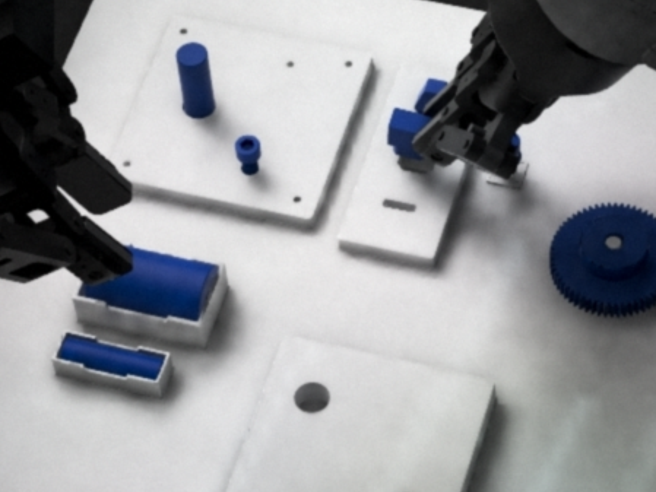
The distance between the camera and the blue peg @ <186, 62> comes out to 5 feet.
The z-distance from the camera to the spot at <634, 321> is 4 feet.
The large blue gear @ <586, 257> sits 4 feet from the camera.
From the viewpoint of this photo, the thin blue cylinder @ <116, 365> is 4 feet away.
The photo places the small blue bolt @ <244, 151> at a depth of 5 feet.
